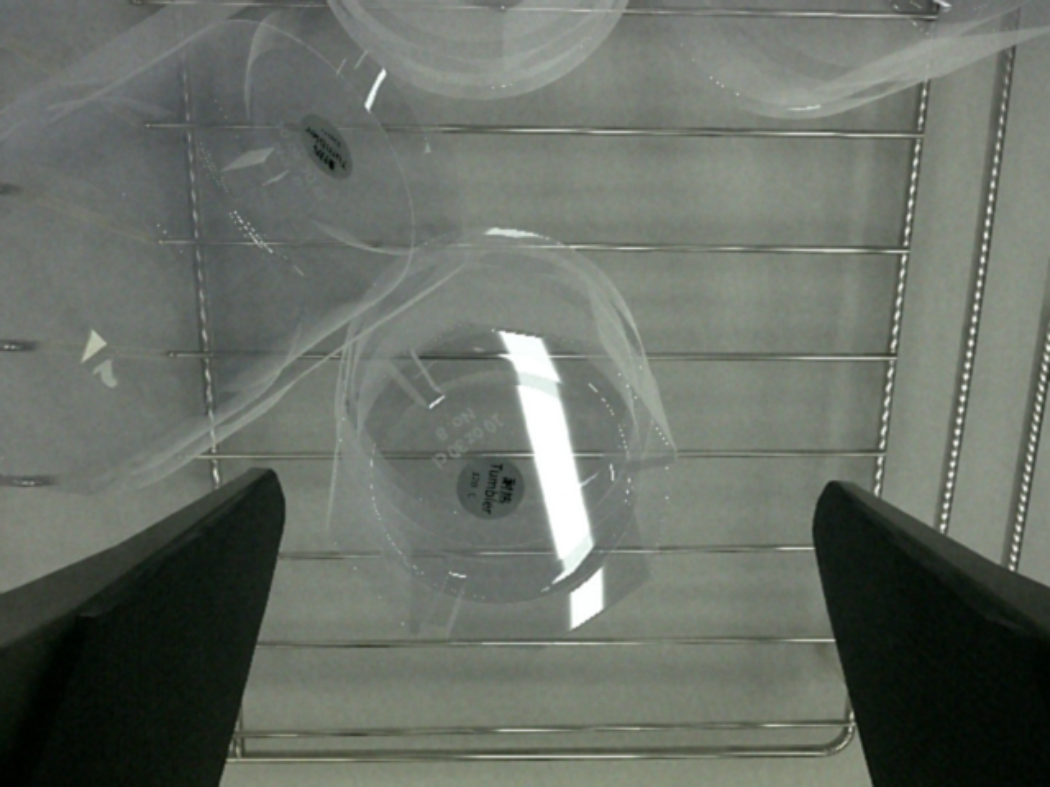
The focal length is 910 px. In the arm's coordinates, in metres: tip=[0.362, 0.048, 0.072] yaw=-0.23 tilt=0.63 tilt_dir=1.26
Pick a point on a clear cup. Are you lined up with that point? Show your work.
Clear cup: pixel (471, 428)
Going straight down, the gripper lands at: (538, 414)
Gap right in the picture ≈ -0.013 m
Gap up in the picture ≈ -0.003 m
Picture right, in the arm's axes = (cos(yaw), sin(yaw)) = (cos(-0.23), sin(-0.23)) = (0.974, -0.228)
Picture up, in the arm's axes = (-sin(yaw), cos(yaw)) = (0.228, 0.974)
Move = gap right × picture right + gap up × picture up = -0.013 × (0.974, -0.228) + (-0.003) × (0.228, 0.974) = (-0.013, 0.000) m
New position = tip + move = (0.362, 0.048) + (-0.013, 0.000) = (0.349, 0.048) m
Distance to move = √((-0.013)² + 0.000²) = 0.013 m
Lined up (within 0.02 m)? 0.013 < 0.02, so yes
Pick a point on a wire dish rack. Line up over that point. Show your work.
Wire dish rack: pixel (885, 415)
Going straight down, the gripper lands at: (538, 414)
Gap right in the picture ≈ 0.105 m
Gap up in the picture ≈ -0.026 m
Picture right, in the arm's axes = (cos(yaw), sin(yaw)) = (cos(-0.23), sin(-0.23)) = (0.974, -0.228)
Picture up, in the arm's axes = (-sin(yaw), cos(yaw)) = (0.228, 0.974)
Move = gap right × picture right + gap up × picture up = 0.105 × (0.974, -0.228) + (-0.026) × (0.228, 0.974) = (0.096, -0.049) m
New position = tip + move = (0.362, 0.048) + (0.096, -0.049) = (0.458, -0.001) m
Distance to move = √(0.096² + (-0.049)²) = 0.108 m
Lined up to begin with (within 0.02 m)? 0.108 ≥ 0.02, so no
